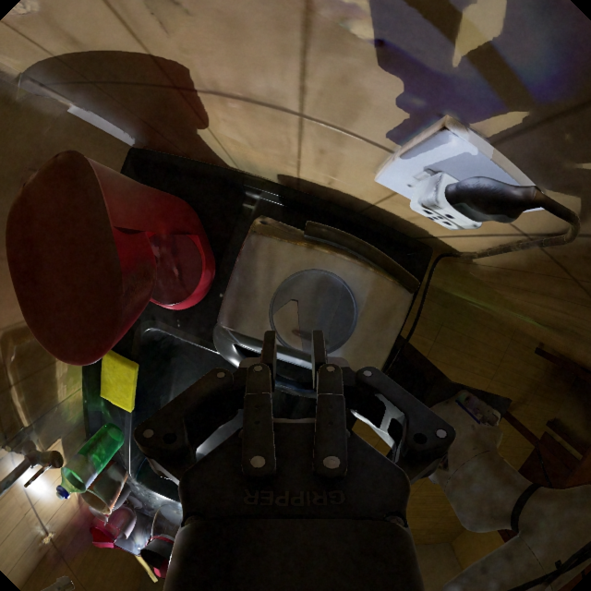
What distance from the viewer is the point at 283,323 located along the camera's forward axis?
0.323 m

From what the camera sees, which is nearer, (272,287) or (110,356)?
(272,287)

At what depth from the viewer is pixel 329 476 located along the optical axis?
0.251 ft

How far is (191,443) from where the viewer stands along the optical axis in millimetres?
110

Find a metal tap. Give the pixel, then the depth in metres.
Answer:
[32, 457], 0.229 metres

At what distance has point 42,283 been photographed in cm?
15.5

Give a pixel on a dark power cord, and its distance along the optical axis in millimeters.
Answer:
(564, 240), 105 millimeters

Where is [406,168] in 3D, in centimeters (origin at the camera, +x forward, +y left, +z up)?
(15.1, -6.9, 7.9)

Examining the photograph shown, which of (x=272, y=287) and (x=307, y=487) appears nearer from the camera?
(x=307, y=487)

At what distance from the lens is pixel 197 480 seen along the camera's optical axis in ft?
0.254

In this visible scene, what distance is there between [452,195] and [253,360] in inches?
5.49

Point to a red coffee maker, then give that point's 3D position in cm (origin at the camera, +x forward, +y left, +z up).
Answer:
[106, 225], at (15.7, 13.0, 4.8)

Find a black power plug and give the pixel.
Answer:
[475, 205]

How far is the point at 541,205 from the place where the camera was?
8.0cm

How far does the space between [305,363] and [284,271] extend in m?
0.115

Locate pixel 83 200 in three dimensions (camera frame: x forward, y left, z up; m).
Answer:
(0.150, 0.151, 0.068)

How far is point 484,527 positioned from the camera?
0.717 ft

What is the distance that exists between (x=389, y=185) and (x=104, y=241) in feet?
0.695

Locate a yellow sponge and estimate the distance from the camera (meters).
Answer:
[123,378], 0.426 meters

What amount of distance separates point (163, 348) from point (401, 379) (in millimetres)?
569

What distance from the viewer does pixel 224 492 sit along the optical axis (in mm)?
74
